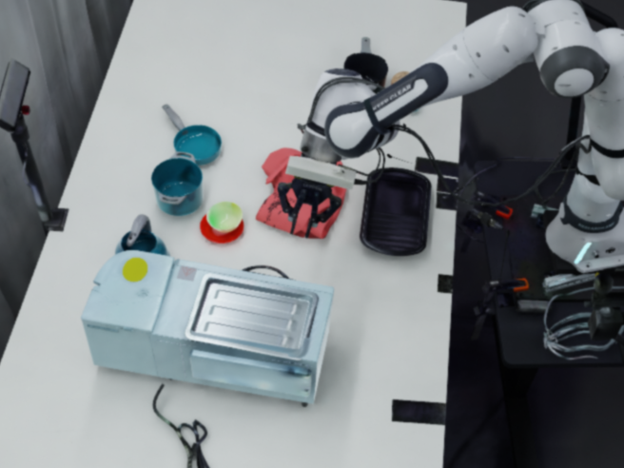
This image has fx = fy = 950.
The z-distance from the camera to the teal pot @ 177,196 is 214 centimeters.
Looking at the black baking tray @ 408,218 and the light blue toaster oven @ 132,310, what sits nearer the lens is the light blue toaster oven.
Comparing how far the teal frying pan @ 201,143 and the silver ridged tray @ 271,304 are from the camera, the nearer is the silver ridged tray.
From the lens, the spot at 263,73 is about 250 centimeters away.
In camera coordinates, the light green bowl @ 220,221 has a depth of 220 centimeters.
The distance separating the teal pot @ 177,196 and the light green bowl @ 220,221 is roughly 12 centimeters.
